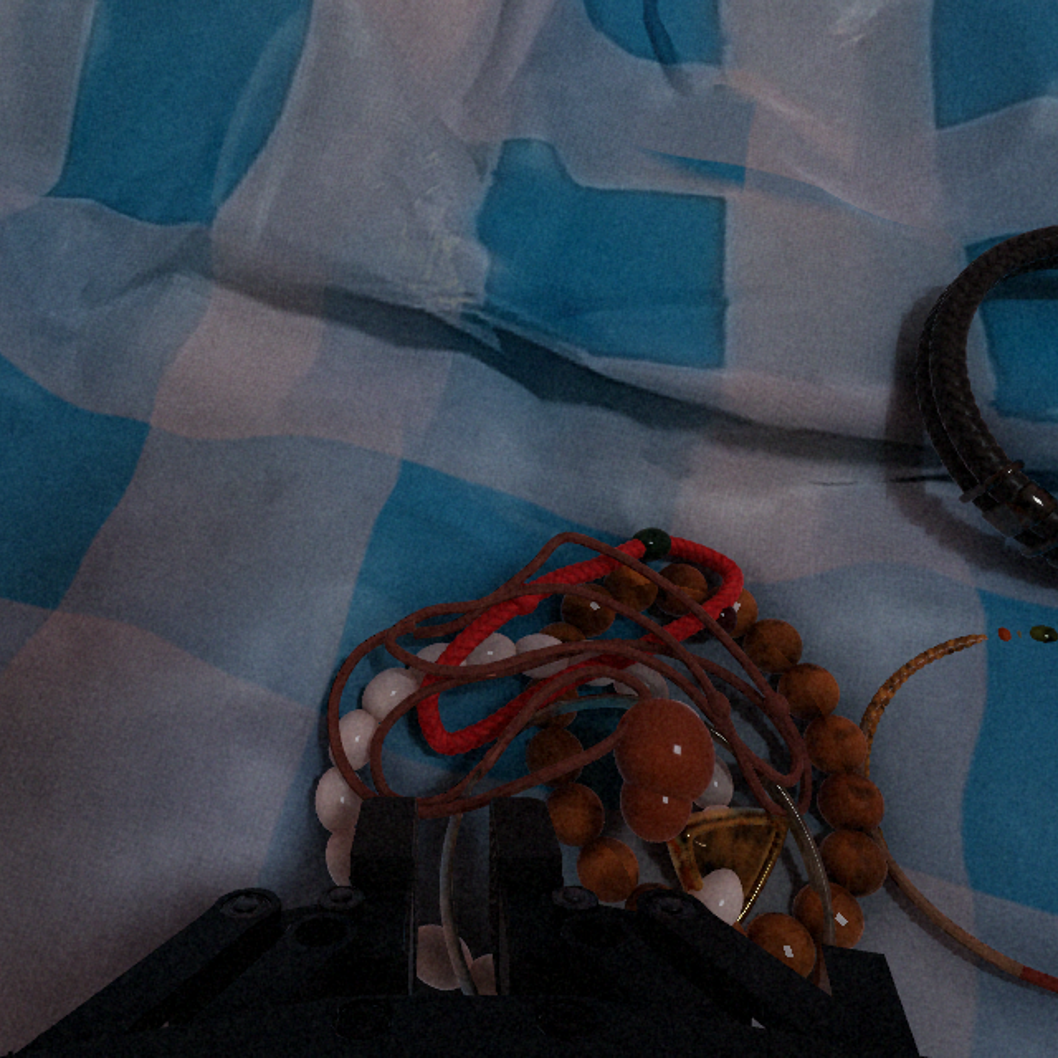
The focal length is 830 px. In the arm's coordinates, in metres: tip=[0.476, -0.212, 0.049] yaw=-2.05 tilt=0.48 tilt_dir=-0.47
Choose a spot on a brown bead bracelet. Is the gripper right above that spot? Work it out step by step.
Brown bead bracelet: at (865, 810)
Spot straight below the gripper: (453, 859)
Gap right in the picture: about 0.069 m
Gap up in the picture: about 0.009 m
Picture right, in the arm's axes = (cos(yaw), sin(yaw)) = (cos(-2.05), sin(-2.05)) = (-0.461, -0.887)
Picture up, in the arm's axes = (-sin(yaw), cos(yaw)) = (0.887, -0.461)
Move = gap right * picture right + gap up * picture up = 0.069 * (-0.461, -0.887) + 0.009 * (0.887, -0.461) = (-0.024, -0.065) m
New position = tip + move = (0.476, -0.212) + (-0.024, -0.065) = (0.452, -0.277) m
Distance to move = sqrt((-0.024)^2 + (-0.065)^2) = 0.069 m
Lined up (within 0.02 m)? 0.069 >= 0.02, so no
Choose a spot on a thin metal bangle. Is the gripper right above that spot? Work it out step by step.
Thin metal bangle: at (774, 792)
Spot straight below the gripper: (453, 859)
Gap right in the picture: about 0.054 m
Gap up in the picture: about 0.011 m
Picture right, in the arm's axes = (cos(yaw), sin(yaw)) = (cos(-2.05), sin(-2.05)) = (-0.461, -0.887)
Picture up, in the arm's axes = (-sin(yaw), cos(yaw)) = (0.887, -0.461)
Move = gap right * picture right + gap up * picture up = 0.054 * (-0.461, -0.887) + 0.011 * (0.887, -0.461) = (-0.015, -0.053) m
New position = tip + move = (0.476, -0.212) + (-0.015, -0.053) = (0.461, -0.265) m
Distance to move = sqrt((-0.015)^2 + (-0.053)^2) = 0.055 m
Lined up (within 0.02 m)? 0.055 >= 0.02, so no
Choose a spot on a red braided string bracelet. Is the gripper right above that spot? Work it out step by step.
Red braided string bracelet: at (721, 605)
Spot straight below the gripper: (453, 859)
Gap right in the picture: about 0.049 m
Gap up in the picture: about 0.044 m
Picture right, in the arm's axes = (cos(yaw), sin(yaw)) = (cos(-2.05), sin(-2.05)) = (-0.461, -0.887)
Picture up, in the arm's axes = (-sin(yaw), cos(yaw)) = (0.887, -0.461)
Move = gap right * picture right + gap up * picture up = 0.049 * (-0.461, -0.887) + 0.044 * (0.887, -0.461) = (0.016, -0.064) m
New position = tip + move = (0.476, -0.212) + (0.016, -0.064) = (0.492, -0.276) m
Distance to move = sqrt(0.016^2 + (-0.064)^2) = 0.066 m
Lined up (within 0.02 m)? 0.066 >= 0.02, so no
